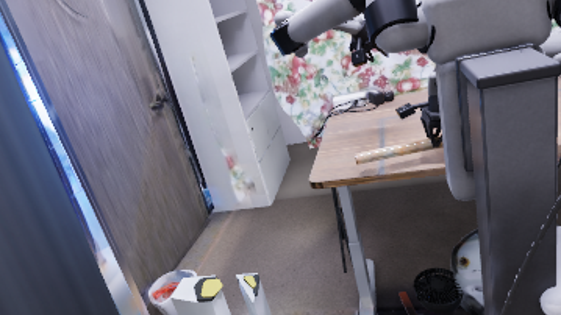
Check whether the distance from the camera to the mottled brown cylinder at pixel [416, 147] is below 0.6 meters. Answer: No
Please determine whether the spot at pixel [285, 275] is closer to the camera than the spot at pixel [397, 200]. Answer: Yes
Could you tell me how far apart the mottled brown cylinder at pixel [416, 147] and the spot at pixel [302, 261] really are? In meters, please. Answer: ~1.35 meters
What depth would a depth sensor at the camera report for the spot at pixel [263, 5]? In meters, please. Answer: Estimated at 1.68 meters.
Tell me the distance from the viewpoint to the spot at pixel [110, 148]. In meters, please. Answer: It's roughly 2.14 meters from the lens.
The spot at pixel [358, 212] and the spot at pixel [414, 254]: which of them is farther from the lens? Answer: The spot at pixel [358, 212] is the more distant one.
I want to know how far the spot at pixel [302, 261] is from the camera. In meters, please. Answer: The spot at pixel [302, 261] sits about 2.30 meters away.
